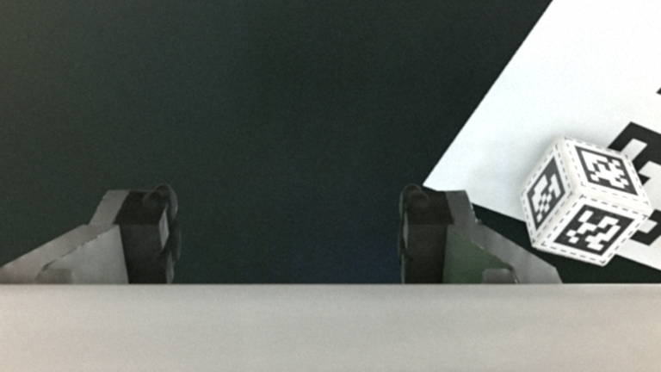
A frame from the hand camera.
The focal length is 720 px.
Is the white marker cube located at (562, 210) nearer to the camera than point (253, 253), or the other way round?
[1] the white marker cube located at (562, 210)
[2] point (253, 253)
1

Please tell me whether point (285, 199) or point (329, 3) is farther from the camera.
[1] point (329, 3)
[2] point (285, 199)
2

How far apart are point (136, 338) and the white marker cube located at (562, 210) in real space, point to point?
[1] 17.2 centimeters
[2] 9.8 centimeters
1

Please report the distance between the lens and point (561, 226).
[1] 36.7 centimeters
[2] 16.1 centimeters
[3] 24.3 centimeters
3

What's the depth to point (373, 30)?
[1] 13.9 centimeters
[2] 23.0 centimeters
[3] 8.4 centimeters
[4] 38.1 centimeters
2

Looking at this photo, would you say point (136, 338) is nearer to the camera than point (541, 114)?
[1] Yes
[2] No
1

